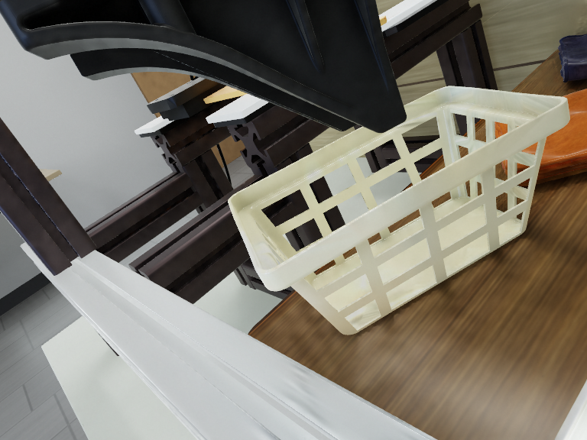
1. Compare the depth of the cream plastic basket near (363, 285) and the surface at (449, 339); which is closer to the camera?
The surface at (449, 339)
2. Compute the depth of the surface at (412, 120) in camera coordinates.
Approximately 0.272 meters
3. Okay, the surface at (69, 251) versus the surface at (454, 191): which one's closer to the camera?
The surface at (454, 191)
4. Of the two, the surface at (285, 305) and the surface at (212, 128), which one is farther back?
The surface at (212, 128)
